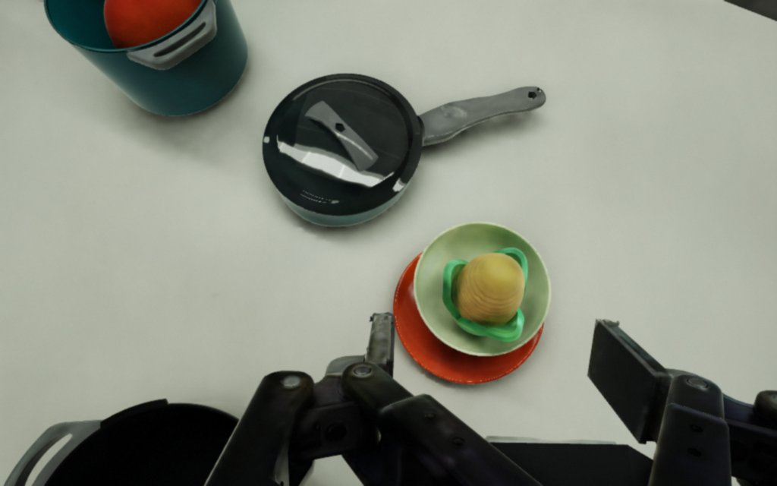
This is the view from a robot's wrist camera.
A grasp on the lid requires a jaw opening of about 113 mm.
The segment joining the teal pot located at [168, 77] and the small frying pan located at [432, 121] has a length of 189 mm.
